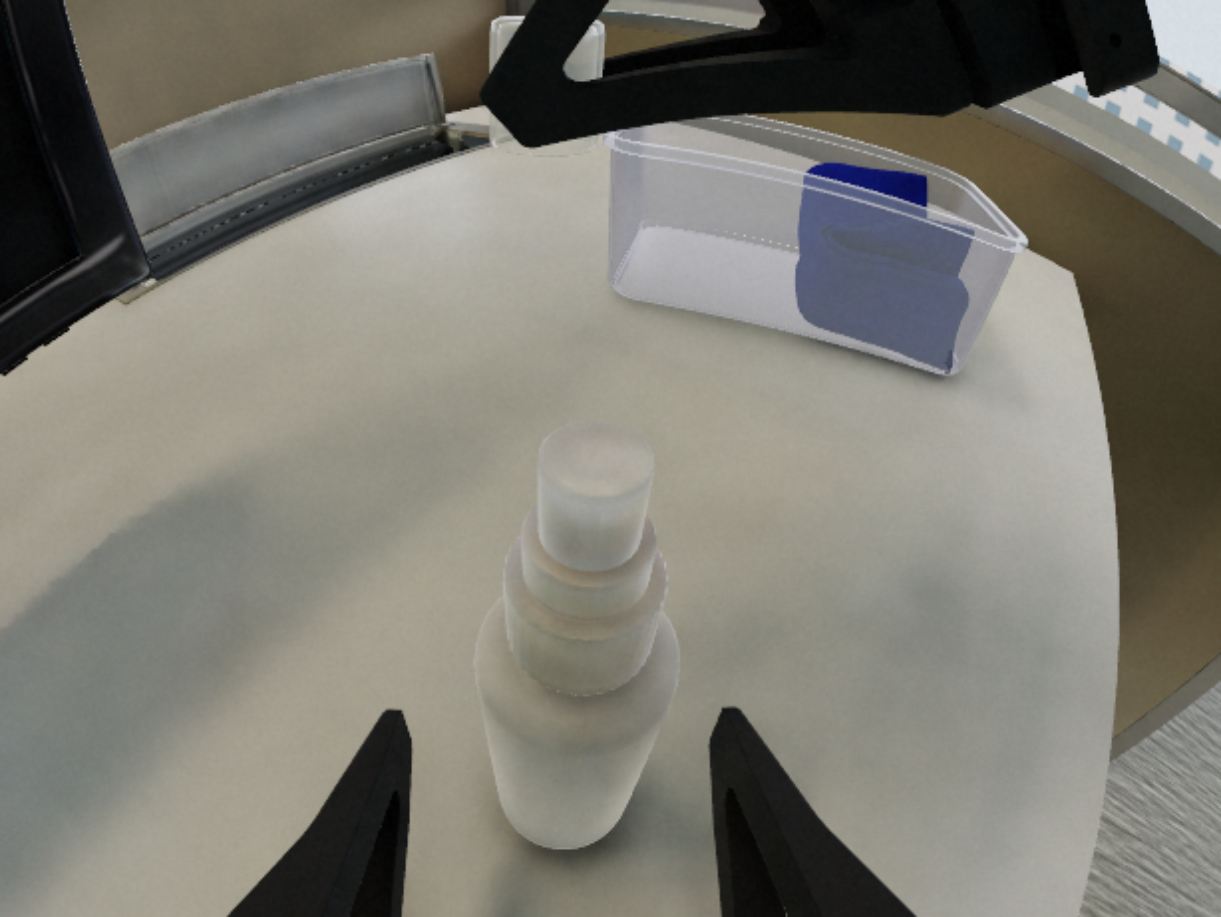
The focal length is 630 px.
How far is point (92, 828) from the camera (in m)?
0.15
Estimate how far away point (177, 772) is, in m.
0.16
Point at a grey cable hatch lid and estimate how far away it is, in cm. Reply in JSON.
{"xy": [164, 193], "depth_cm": 44.8}
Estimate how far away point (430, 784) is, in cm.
16.7
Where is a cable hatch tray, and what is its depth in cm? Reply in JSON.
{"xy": [164, 265], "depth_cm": 50.3}
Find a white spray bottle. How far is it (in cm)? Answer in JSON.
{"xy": [599, 605], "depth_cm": 8.0}
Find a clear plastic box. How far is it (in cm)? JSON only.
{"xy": [790, 229], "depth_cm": 27.1}
